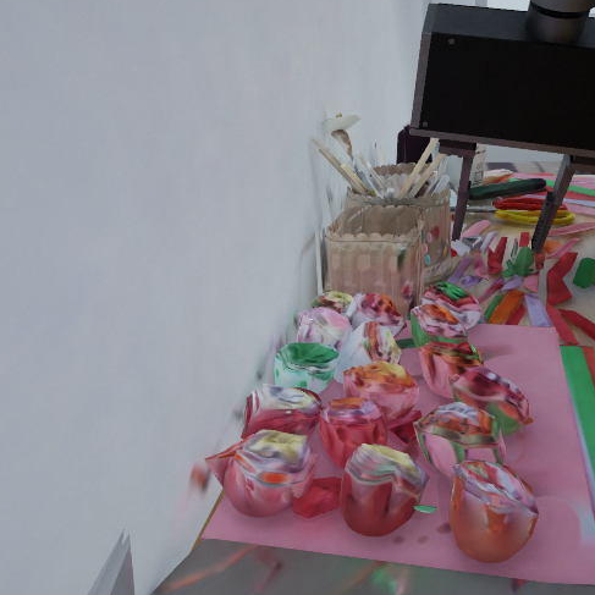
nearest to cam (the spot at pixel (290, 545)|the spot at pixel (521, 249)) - the spot at pixel (290, 545)
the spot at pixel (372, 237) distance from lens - 24 in
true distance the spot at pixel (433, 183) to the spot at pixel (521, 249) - 5 in
